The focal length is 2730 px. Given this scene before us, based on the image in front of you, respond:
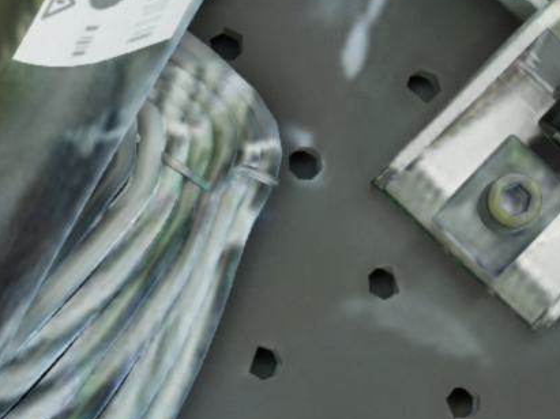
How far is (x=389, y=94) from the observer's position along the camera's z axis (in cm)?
48.3

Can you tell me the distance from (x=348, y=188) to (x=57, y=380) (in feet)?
0.20

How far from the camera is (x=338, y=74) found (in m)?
0.48

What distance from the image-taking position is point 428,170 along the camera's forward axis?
0.48 meters

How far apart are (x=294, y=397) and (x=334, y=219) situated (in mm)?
32

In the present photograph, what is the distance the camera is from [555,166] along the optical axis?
0.48 meters

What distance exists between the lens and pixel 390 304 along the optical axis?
480 mm

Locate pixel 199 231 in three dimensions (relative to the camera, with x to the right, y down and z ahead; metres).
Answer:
(-0.014, 0.004, 0.464)

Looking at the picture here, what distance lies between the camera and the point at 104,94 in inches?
17.12

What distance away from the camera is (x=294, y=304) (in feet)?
1.57

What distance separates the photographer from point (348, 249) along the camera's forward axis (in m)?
0.48

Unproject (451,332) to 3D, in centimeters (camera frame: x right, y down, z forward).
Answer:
(3.0, 2.2, 48.0)

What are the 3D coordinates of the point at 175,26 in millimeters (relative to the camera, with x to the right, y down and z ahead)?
(-17, -30, 440)

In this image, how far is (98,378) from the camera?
46.1cm
